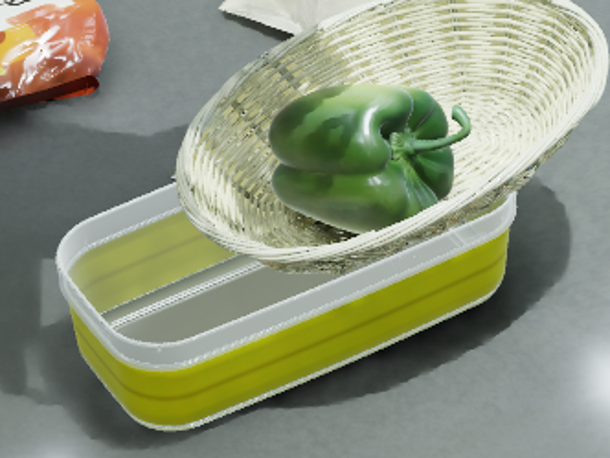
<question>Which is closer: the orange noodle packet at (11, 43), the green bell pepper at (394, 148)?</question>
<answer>green bell pepper</answer>
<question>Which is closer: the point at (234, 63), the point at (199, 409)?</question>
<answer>point at (199, 409)</answer>
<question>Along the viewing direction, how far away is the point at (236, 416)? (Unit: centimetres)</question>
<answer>139</answer>
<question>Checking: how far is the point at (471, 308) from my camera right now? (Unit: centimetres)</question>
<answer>145</answer>
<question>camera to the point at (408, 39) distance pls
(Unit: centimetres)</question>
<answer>146</answer>
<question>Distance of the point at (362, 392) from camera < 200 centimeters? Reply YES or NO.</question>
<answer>YES.</answer>
